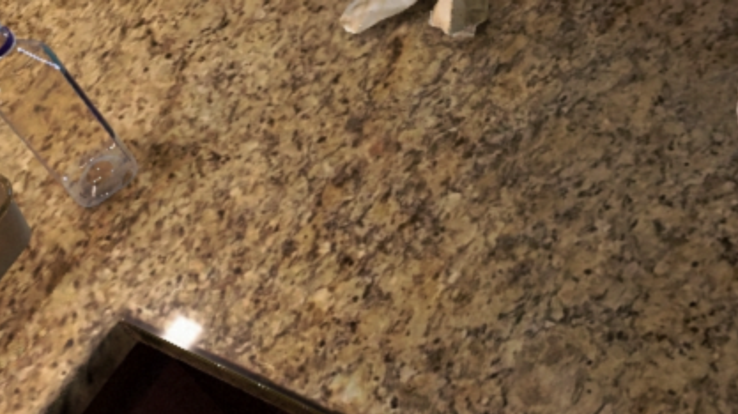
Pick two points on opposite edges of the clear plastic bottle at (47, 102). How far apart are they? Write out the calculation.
Physical size ≈ 6.1 cm
Endpoints: (12, 130), (75, 81)
Size in pixels = √((75 − 12)² + (130 − 81)²) = 80 px
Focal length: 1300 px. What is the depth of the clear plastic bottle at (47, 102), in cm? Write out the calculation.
Depth = focal length × physical size / size in pixels = 1300 × 6.1 / 80 = 99.1 cm
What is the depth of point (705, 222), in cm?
90.2
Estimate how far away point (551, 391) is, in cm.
86.5
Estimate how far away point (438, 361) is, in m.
0.902
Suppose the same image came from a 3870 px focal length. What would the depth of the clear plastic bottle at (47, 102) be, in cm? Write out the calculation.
Depth = focal length × physical size / size in pixels = 3870 × 6.1 / 80 = 295.1 cm
